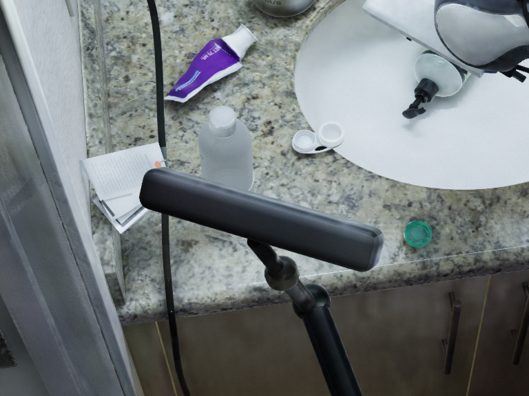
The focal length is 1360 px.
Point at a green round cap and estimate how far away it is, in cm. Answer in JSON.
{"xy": [412, 235], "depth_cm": 152.6}
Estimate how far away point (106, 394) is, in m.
1.558
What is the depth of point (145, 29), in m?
1.701
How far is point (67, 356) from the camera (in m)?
1.453
